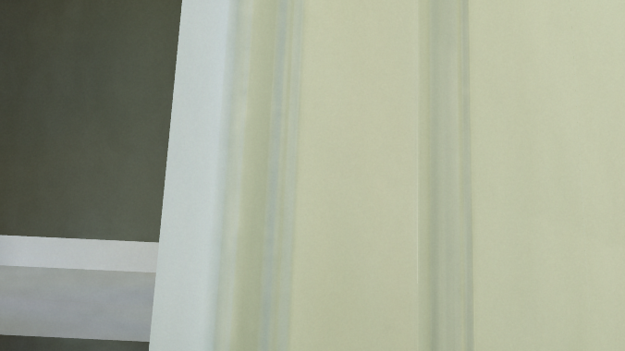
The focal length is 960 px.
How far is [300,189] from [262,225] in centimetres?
1.1

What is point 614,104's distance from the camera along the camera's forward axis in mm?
376

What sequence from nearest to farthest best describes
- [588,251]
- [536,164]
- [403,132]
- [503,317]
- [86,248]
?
[403,132] → [503,317] → [536,164] → [588,251] → [86,248]

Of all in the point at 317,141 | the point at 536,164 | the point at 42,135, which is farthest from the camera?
the point at 42,135

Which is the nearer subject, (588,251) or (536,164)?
(536,164)

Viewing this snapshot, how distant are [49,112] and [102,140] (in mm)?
52

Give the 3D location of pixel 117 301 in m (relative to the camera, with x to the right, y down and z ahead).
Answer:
(-0.118, 0.077, 0.586)

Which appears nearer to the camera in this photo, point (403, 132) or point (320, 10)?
point (320, 10)

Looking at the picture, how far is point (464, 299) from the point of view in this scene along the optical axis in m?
0.22

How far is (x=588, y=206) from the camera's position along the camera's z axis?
0.32 metres

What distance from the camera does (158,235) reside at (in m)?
0.77

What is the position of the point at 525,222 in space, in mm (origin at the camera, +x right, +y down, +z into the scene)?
(57, 12, 259)

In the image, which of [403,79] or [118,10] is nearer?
[403,79]

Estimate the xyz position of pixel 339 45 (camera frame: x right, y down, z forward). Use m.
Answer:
(0.005, -0.024, 0.177)

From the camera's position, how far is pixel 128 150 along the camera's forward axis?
795 millimetres

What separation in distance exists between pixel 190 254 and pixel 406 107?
7.0cm

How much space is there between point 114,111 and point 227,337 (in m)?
0.69

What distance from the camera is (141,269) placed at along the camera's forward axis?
19.72 inches

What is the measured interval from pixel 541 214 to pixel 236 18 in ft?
0.47

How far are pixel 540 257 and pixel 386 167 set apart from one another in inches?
3.76

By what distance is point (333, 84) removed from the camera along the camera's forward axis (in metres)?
0.17

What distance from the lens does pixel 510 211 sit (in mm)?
250

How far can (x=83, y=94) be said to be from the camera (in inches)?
31.85
